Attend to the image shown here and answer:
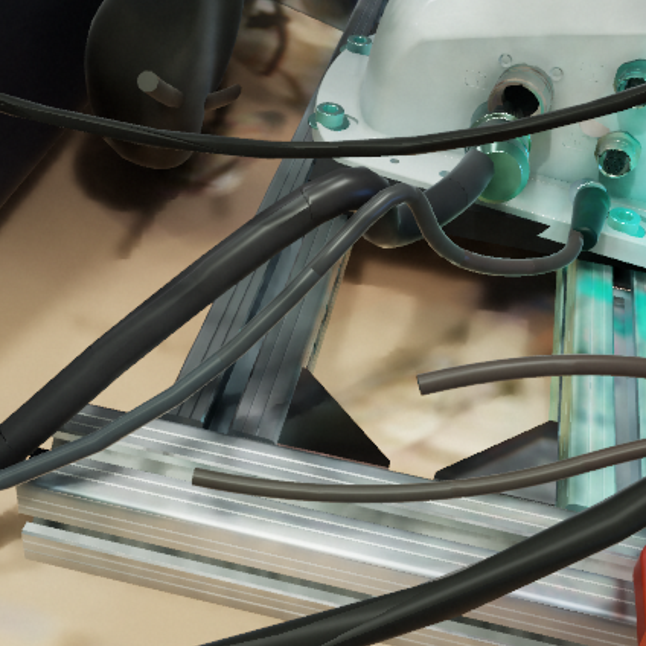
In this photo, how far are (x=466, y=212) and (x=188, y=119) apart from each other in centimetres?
13.1

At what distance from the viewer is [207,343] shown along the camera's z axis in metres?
0.367

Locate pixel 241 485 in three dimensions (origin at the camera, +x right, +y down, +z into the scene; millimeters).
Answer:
(-23, 45, 300)

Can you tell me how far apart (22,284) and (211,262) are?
16.6 centimetres

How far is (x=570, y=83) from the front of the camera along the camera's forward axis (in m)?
0.410

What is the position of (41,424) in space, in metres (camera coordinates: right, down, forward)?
(-0.080, 0.029, 0.307)

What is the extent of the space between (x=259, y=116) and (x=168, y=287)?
0.934 feet

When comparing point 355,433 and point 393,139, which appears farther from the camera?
point 355,433

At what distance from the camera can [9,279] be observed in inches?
17.39

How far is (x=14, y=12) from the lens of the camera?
427mm

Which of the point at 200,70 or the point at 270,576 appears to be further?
the point at 200,70

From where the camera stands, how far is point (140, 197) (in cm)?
49.9

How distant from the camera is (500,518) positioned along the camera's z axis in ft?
1.042

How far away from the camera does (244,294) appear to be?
39.1 centimetres

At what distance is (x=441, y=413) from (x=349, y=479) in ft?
0.296

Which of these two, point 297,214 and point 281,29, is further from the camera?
point 281,29

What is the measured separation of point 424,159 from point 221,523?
0.201 metres

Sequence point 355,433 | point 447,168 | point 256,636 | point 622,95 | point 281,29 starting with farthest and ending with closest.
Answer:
point 281,29, point 447,168, point 355,433, point 622,95, point 256,636

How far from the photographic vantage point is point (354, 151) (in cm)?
26.3

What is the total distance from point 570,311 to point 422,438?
7.7 centimetres

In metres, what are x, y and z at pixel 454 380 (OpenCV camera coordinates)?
(0.031, 0.013, 0.250)

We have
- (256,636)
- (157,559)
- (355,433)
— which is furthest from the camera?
(355,433)

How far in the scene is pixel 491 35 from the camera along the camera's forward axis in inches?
16.17
